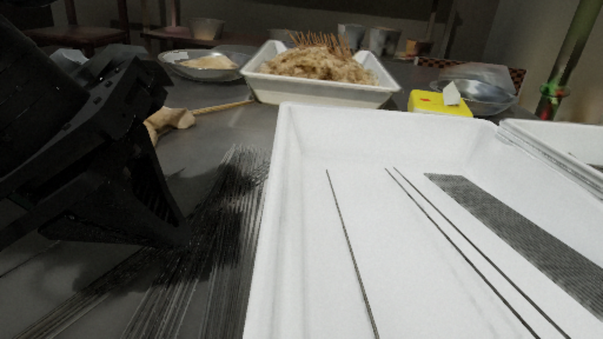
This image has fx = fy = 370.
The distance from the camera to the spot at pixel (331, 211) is 35.1 cm.
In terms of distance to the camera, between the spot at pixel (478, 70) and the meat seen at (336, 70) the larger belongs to the spot at pixel (478, 70).
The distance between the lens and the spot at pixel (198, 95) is 65.1 cm.
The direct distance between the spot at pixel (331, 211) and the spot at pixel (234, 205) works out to 9.2 cm.
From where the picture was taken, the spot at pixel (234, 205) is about 34.0 cm away.
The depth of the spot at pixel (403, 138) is 46.4 cm.
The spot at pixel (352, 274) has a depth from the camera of 27.6 cm.
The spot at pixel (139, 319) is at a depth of 22.3 cm.
